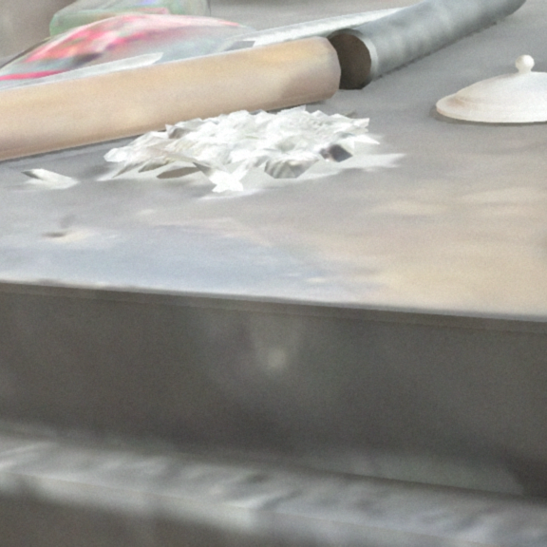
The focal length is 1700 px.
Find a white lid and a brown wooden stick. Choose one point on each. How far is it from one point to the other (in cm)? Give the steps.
White lid: pixel (497, 93), depth ≈ 27.0 cm
Brown wooden stick: pixel (311, 72), depth ≈ 29.0 cm
Difference in the image plane ≈ 2.7 cm
Depth difference = 29.0 - 27.0 = 2.0 cm
Distance = √(difference in the image plane² + depth difference²) = √(2.7² + 2.0²) = 3.4 cm
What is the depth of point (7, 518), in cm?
20.3
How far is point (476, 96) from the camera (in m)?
0.272
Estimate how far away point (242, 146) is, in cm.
24.8
